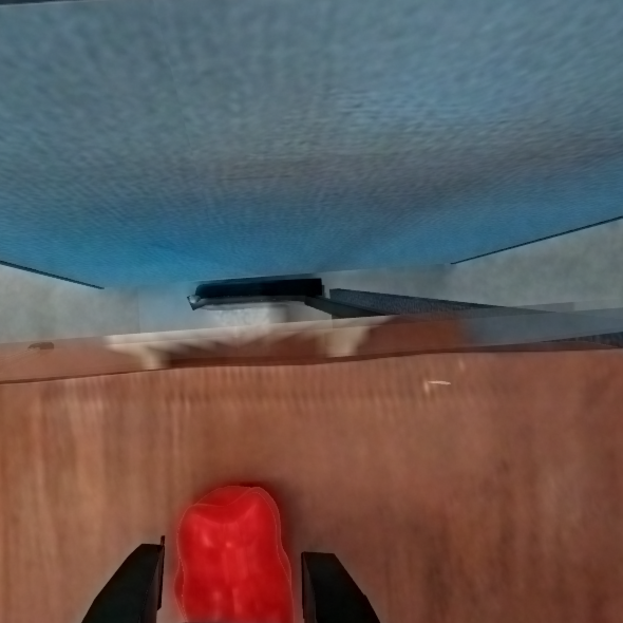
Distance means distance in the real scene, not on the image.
1. Measure how far point [308, 465] and point [526, 570] are from each other.
about 0.115 meters
2. Give me the range from the camera to point [426, 367].
about 0.209 meters
3. Distance of point [188, 384] from the lens?
about 0.183 meters
4. How far into the scene is point [229, 475], counting from the camera?
about 0.192 meters
